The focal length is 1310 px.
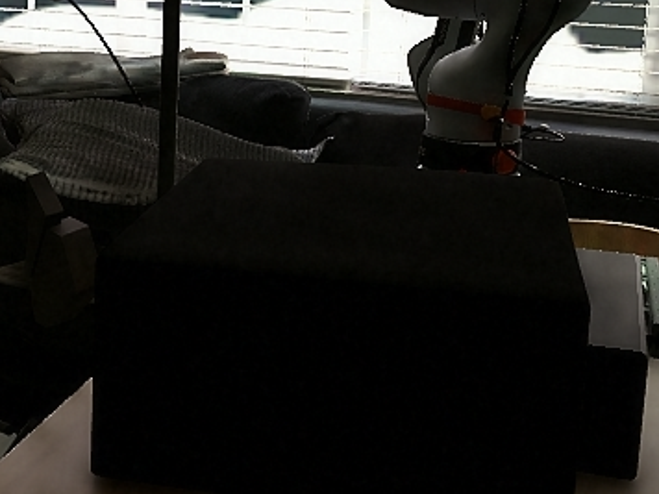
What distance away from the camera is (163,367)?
3.298ft

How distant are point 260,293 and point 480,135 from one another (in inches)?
25.28

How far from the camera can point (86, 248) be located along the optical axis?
1.614 m

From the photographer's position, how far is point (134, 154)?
199.9cm

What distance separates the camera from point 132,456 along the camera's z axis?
1.026 m

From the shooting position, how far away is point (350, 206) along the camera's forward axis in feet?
3.922

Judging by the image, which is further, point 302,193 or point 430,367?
point 302,193

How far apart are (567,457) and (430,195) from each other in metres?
0.339

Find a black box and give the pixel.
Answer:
[293, 370]

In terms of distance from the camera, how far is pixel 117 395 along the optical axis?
1.015 m

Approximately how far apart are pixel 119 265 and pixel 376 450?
23.4 centimetres

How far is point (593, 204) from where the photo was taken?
2358mm

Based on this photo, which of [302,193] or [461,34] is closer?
[302,193]

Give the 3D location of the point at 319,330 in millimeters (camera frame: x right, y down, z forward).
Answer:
(-9, 61, 984)

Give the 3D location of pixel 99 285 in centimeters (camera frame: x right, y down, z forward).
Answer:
(-17.6, 3.0, 99.8)

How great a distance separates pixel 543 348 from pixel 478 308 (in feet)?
0.172

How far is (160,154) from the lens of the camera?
173.4 centimetres
